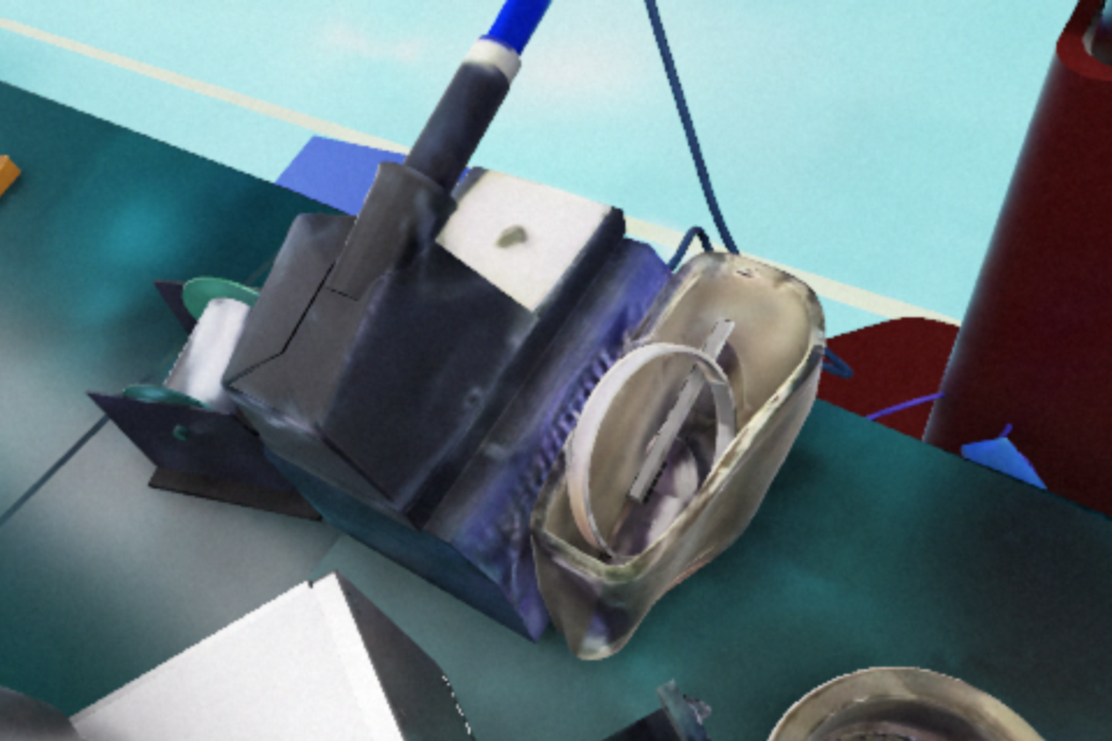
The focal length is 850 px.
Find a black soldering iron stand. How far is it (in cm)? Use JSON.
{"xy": [406, 334], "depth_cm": 27.3}
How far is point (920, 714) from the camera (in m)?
0.287
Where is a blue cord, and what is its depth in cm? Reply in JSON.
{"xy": [679, 103], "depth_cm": 37.0}
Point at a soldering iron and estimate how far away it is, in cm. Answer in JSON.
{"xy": [450, 114], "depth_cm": 27.8}
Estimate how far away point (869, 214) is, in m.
1.329
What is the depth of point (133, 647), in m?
0.410
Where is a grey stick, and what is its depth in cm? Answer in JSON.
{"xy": [689, 390], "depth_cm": 33.6}
